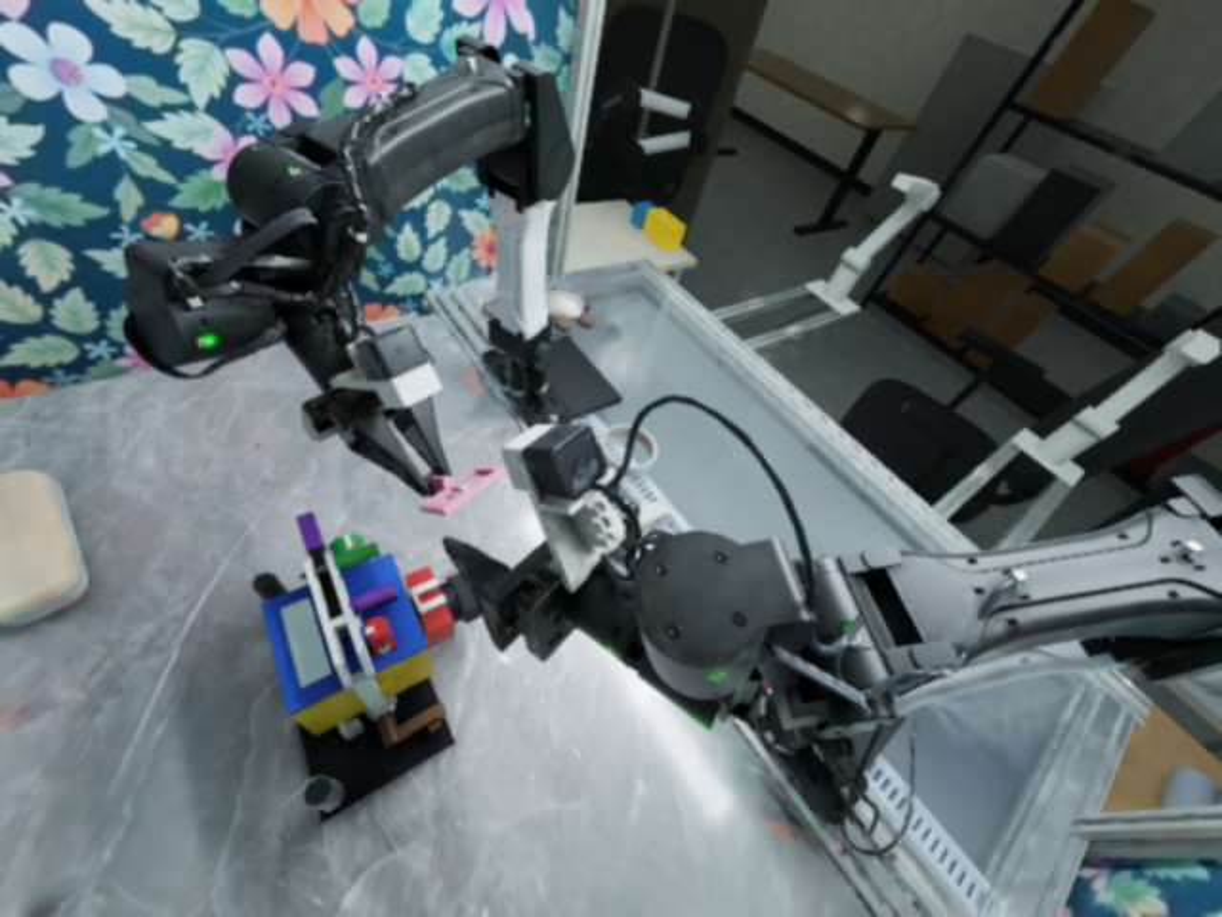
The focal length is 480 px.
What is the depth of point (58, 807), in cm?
40.6
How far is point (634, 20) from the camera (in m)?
1.55
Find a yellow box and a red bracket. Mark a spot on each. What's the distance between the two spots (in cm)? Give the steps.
Yellow box: pixel (337, 707), depth ≈ 42.1 cm
Red bracket: pixel (421, 585), depth ≈ 47.5 cm
Gap in the image plane ≈ 10.6 cm
Depth gap = 47.5 − 42.1 = 5.4 cm
Total distance = √(gap in the image plane² + depth gap²) = √(10.6² + 5.4²) = 11.9 cm
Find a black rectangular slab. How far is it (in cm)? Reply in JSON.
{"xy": [342, 757], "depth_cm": 46.1}
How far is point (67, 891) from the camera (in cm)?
37.9
